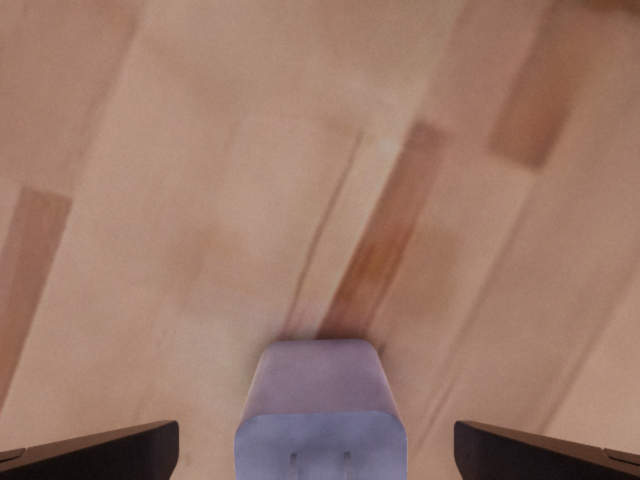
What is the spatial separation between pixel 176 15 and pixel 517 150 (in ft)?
0.389

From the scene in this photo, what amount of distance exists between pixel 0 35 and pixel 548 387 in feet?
0.720

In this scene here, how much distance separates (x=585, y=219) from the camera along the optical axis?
0.408 ft

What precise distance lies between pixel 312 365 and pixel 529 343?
3.15 inches

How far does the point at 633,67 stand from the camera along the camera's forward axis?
0.118 metres

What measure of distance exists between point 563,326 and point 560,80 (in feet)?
0.275

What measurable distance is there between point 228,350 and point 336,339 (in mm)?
39

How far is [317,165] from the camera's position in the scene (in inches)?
4.78

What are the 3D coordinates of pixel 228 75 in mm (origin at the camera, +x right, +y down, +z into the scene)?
(-30, -53, 117)

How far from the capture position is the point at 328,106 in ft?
0.390

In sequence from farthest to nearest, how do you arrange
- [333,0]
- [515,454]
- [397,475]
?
[333,0] → [397,475] → [515,454]

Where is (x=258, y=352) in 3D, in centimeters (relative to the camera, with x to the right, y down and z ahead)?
(-2.2, 4.0, 13.0)

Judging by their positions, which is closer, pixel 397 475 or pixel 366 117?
pixel 397 475

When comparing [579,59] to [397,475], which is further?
[579,59]

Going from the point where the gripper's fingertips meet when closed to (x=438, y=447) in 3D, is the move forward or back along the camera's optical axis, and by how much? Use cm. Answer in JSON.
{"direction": "forward", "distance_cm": 4.1}

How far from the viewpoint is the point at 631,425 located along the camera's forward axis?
13.4cm

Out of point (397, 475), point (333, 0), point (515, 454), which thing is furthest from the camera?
point (333, 0)

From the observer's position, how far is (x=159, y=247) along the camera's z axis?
124mm

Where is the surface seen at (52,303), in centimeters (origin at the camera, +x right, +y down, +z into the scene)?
(-9.3, 2.2, 12.7)

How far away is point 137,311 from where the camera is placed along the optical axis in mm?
127

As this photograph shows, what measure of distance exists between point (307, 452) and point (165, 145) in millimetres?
100

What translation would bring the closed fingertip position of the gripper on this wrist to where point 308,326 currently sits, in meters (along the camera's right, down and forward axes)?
(-0.003, -0.020, 0.035)

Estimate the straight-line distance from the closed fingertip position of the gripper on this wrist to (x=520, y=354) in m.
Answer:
0.082

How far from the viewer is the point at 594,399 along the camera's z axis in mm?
133

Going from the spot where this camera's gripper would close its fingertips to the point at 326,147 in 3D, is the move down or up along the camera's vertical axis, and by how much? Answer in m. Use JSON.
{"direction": "up", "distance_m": 0.081}

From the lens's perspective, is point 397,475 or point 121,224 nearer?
point 397,475

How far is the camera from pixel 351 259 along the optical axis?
12.6cm
